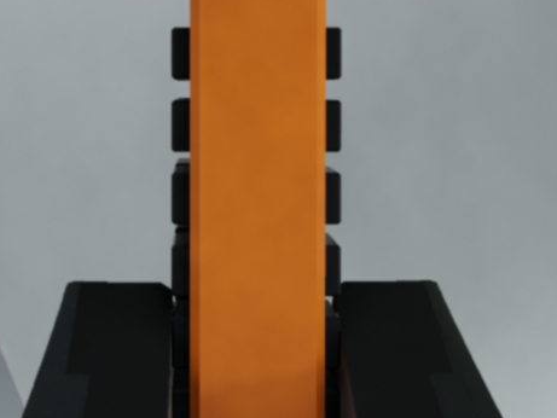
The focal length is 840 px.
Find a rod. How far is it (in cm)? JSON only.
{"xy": [271, 320], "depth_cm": 8.6}
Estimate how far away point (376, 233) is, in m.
0.270
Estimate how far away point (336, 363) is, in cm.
8.9
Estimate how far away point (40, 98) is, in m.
0.269
